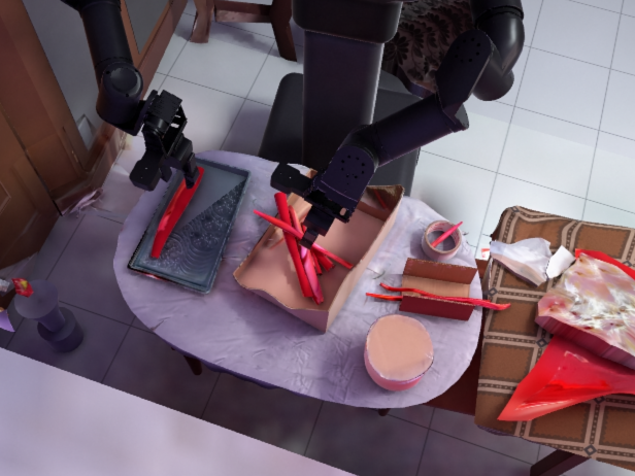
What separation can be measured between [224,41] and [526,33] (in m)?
1.151

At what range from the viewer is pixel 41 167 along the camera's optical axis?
206.3 cm

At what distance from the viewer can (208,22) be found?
252.5cm

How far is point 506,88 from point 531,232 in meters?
0.561

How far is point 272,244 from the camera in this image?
161.9cm

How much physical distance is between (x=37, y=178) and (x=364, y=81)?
1019 millimetres

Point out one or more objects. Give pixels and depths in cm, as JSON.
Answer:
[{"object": "dark grey tray", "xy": [187, 265], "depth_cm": 158.1}, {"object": "large red sheet", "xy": [546, 382], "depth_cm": 147.4}, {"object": "long red stick", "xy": [283, 226], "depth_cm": 157.3}, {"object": "red cylinder", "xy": [395, 343], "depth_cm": 140.1}]

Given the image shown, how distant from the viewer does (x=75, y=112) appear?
2059mm

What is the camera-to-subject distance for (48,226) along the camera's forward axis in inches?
86.08

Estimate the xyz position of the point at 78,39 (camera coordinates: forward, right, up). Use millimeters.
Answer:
(1970, -666, 554)

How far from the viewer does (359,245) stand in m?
1.624

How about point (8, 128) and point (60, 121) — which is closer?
point (8, 128)

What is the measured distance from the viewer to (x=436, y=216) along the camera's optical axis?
1675 mm

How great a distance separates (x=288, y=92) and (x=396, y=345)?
108.1 cm

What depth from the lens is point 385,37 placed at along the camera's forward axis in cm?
151.4

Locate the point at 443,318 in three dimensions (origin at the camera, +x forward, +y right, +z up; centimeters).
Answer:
(154.8, 27.8, -17.8)

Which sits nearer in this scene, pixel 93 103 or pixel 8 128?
pixel 8 128

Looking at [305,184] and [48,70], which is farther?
[48,70]
